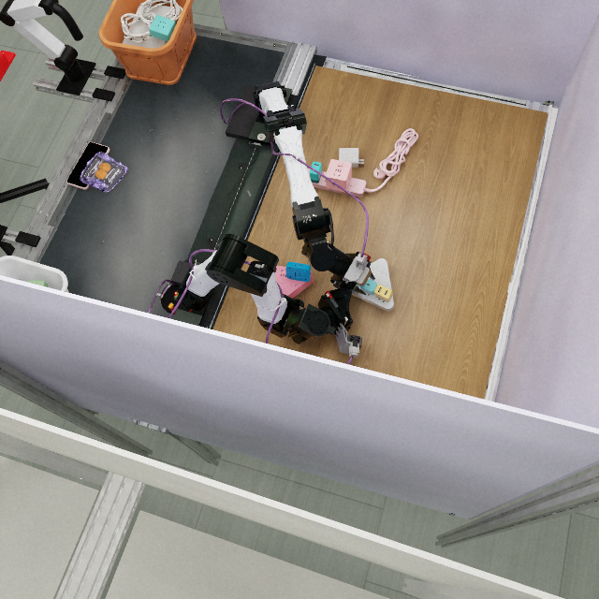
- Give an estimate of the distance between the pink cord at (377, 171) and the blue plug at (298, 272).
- 1.3 ft
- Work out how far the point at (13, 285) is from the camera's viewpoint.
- 2.5 ft
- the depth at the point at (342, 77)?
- 6.5 ft
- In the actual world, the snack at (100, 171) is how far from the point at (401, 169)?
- 2.8 ft
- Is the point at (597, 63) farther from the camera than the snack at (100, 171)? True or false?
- false
